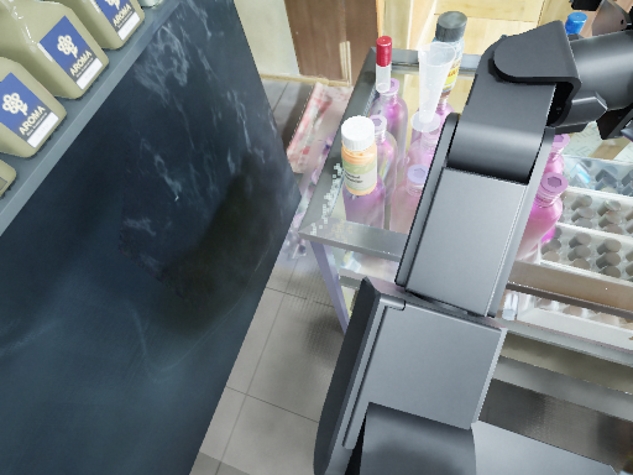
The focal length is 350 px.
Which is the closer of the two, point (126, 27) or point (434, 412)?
point (434, 412)

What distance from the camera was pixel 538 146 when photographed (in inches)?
9.69

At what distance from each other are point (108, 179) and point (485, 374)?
657 mm

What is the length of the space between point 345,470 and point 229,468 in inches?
45.37

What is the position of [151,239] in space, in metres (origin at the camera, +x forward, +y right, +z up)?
(0.768, -0.362, -0.004)

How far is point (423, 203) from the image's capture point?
27.8cm

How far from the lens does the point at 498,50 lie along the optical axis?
0.874 feet

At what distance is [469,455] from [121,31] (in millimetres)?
609

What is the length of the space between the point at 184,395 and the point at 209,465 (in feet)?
1.124

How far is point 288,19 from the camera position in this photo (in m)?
1.687

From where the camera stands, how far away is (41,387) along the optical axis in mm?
599

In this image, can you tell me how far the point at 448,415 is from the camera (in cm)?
25.1

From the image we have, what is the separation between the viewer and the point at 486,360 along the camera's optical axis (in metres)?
0.248

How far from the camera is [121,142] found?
25.21 inches

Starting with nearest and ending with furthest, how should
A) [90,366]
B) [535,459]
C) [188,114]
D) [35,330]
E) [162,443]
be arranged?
[35,330] → [90,366] → [188,114] → [535,459] → [162,443]

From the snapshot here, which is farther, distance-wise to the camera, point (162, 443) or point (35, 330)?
point (162, 443)

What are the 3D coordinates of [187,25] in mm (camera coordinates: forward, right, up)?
(726, -268, 439)

